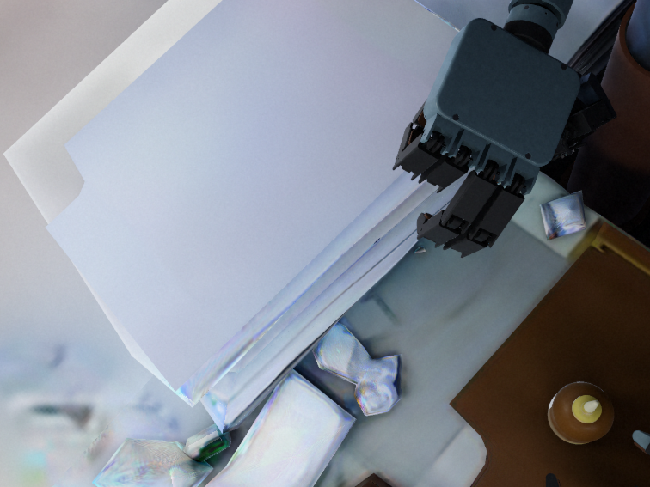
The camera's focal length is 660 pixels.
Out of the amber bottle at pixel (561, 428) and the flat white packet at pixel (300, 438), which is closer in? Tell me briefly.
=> Pretty sure it's the amber bottle.
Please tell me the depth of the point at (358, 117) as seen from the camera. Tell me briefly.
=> Around 84.1 cm.
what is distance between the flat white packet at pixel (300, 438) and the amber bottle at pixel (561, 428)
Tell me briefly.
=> Best guess: 33.7 cm.
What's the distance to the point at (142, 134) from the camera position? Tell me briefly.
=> Close to 90.3 cm.
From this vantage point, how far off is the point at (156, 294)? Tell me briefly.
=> I'd estimate 82.3 cm.
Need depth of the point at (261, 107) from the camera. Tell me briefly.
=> 87.6 cm from the camera.
